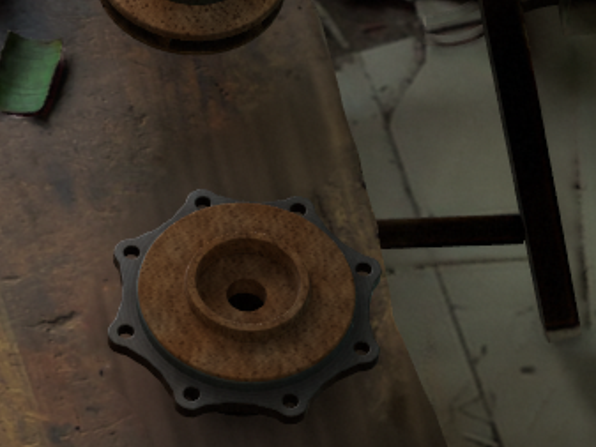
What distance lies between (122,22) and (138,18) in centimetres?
2.6

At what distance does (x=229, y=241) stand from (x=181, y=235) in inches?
1.38

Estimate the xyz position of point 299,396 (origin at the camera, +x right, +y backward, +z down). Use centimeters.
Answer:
(0.1, -253.9, 11.7)

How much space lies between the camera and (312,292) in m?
2.573

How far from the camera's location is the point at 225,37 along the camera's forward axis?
2.719 meters

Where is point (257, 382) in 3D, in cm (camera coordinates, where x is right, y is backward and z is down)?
(-2.7, -253.0, 10.7)

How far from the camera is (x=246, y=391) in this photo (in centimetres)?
253.7

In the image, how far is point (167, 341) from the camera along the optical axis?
8.336 feet

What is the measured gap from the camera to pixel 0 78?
2763 mm

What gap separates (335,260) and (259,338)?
0.288 ft

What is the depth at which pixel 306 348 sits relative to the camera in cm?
254.6

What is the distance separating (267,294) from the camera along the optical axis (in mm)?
2580

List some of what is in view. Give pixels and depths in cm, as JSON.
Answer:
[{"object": "round brown flanged hub", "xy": [236, 327], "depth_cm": 254.0}, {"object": "curled green scrap", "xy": [16, 85], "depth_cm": 276.4}]

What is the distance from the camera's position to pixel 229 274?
101.82 inches

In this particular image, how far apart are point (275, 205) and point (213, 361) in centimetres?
15.0
